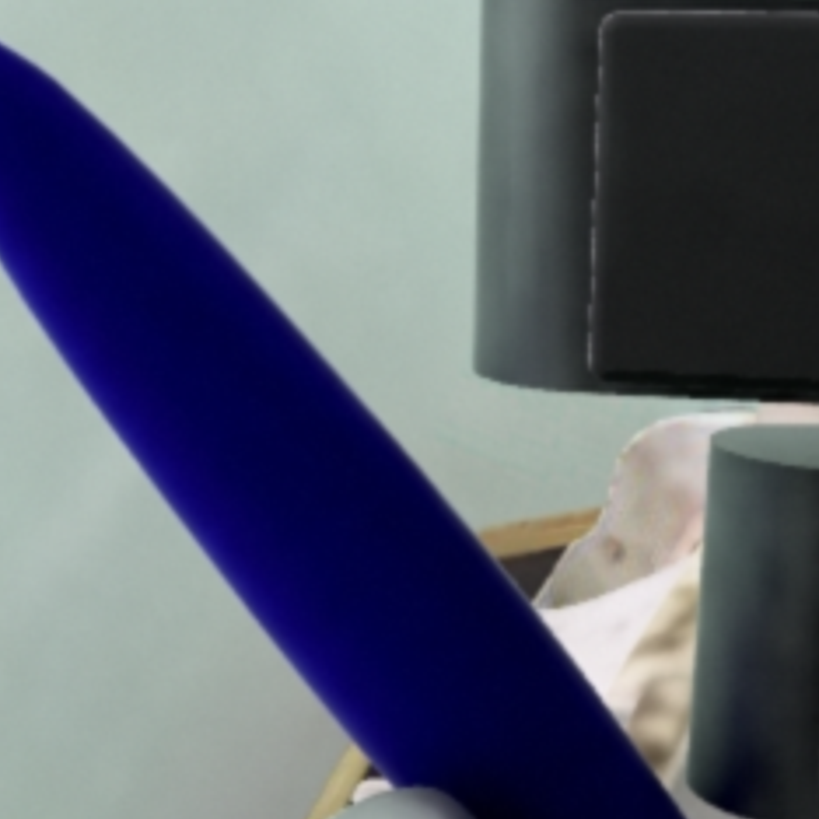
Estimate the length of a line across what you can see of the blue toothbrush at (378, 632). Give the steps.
True size ≈ 1.3 cm
Edge pixels: (308, 689), (485, 547)
Apparent size = √((485 - 308)² + (689 - 547)²) = 227 px
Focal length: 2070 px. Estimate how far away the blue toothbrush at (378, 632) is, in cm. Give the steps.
Depth = focal length × true size / apparent size = 2070 × 1.3 / 227 = 11.9 cm
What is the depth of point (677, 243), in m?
0.113
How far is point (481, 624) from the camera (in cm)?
12.1
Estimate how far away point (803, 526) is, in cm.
12.4
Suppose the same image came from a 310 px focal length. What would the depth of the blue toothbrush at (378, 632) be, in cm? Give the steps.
Depth = focal length × true size / apparent size = 310 × 1.3 / 227 = 1.8 cm
